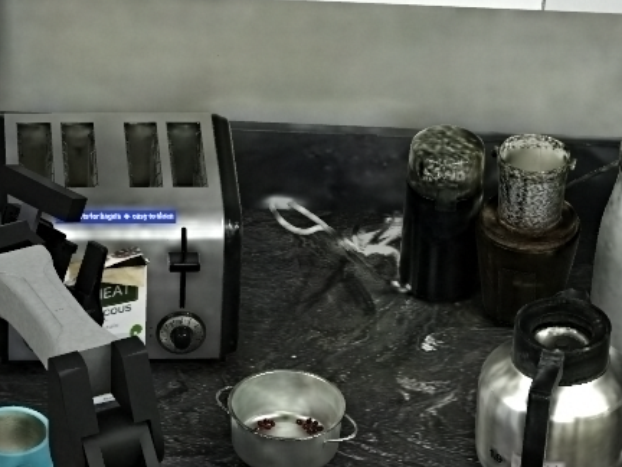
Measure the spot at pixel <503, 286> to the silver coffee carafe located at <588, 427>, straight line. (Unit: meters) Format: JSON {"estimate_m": 0.30}
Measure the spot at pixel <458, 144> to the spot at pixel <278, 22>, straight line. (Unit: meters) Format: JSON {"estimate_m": 0.25}
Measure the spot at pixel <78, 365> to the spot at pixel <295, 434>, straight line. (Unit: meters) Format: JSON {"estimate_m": 0.54}
